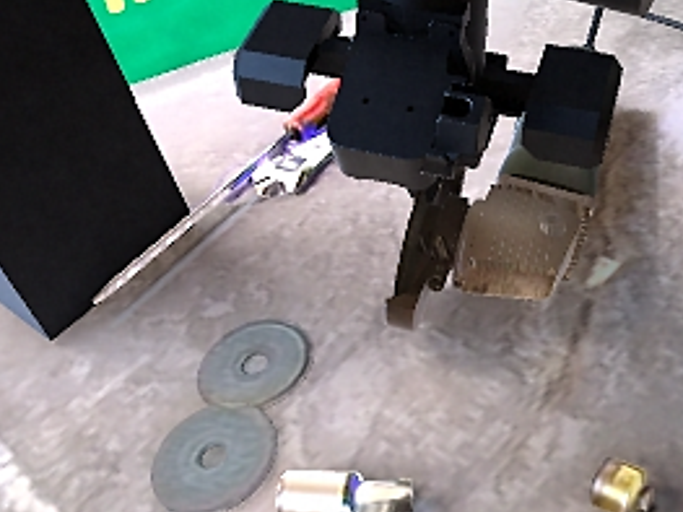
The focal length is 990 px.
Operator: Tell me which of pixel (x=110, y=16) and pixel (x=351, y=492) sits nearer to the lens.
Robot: For pixel (x=110, y=16) versus pixel (x=351, y=492), closer to the camera is pixel (x=351, y=492).
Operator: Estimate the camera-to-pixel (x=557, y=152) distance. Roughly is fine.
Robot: The camera sees pixel (x=557, y=152) at a depth of 46 cm.
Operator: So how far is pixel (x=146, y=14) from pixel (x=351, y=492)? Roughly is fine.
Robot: distance from pixel (x=146, y=14) to pixel (x=351, y=492) is roughly 70 cm
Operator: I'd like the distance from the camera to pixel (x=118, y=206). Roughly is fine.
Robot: From the lens, pixel (x=118, y=206) is about 72 cm away.
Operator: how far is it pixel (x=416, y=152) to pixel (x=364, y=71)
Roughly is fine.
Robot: Between pixel (x=416, y=152) and pixel (x=364, y=71), the distance is 5 cm.
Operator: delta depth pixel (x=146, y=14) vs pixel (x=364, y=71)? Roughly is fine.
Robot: With pixel (x=364, y=71) set to zero depth, pixel (x=146, y=14) sits at 63 cm.
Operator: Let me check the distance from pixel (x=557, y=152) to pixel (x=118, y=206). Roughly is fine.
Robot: The distance of pixel (x=557, y=152) from pixel (x=118, y=206) is about 37 cm.
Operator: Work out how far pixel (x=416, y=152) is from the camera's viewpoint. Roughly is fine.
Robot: Seen from the camera, pixel (x=416, y=152) lies at a depth of 42 cm.
